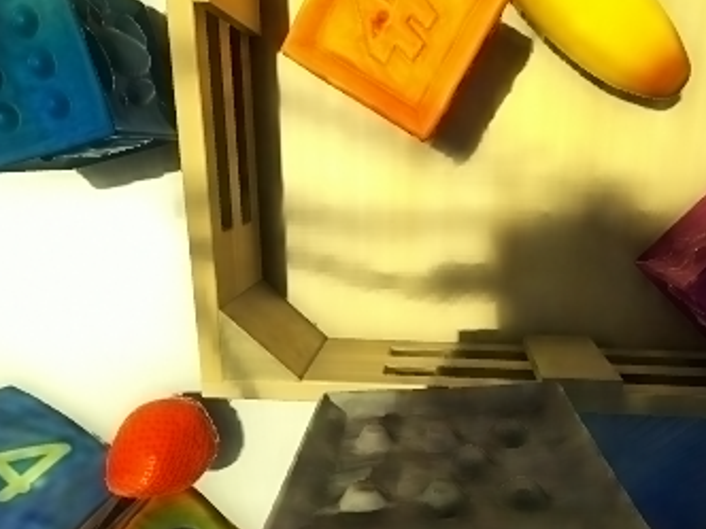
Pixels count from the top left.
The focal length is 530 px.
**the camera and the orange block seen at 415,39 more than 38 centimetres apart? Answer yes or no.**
No.

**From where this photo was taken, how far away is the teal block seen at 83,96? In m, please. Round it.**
Depth: 0.19 metres.

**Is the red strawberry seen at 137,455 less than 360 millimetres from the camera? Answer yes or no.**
Yes.

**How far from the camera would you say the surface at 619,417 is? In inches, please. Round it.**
About 9 inches.

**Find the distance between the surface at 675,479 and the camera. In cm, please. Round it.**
Maybe 24 centimetres.

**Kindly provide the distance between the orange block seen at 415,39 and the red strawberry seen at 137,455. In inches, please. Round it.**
~8 inches

